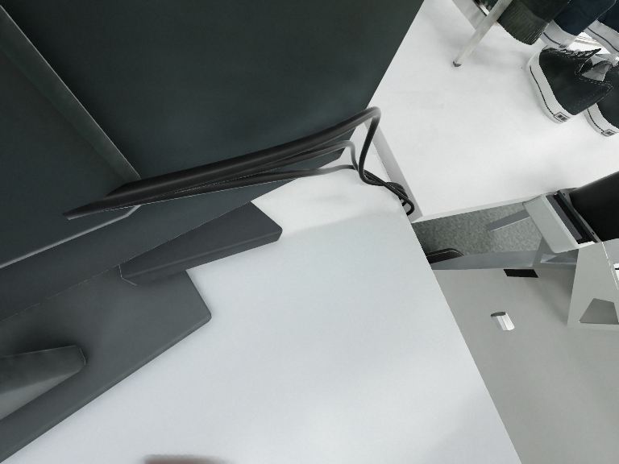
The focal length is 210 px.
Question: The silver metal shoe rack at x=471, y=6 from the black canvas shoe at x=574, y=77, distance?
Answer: Approximately 10.5 in.

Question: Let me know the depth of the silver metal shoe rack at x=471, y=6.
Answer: Approximately 15.7 in.

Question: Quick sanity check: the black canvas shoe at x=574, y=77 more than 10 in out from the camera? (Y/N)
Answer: Y.

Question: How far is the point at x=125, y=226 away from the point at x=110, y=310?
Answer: Approximately 3.8 in.

